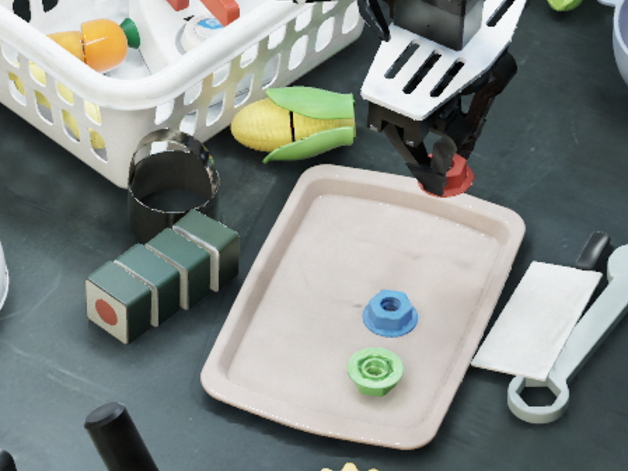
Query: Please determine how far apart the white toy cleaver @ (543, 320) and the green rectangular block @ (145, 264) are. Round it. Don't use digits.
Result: twenty-five centimetres
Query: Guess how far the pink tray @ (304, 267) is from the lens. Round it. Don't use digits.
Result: two hundred fifty-seven centimetres
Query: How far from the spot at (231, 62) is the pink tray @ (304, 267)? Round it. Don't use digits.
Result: fourteen centimetres
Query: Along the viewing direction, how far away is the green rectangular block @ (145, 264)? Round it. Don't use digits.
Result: two hundred fifty-two centimetres
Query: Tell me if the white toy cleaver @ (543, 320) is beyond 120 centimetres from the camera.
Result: yep
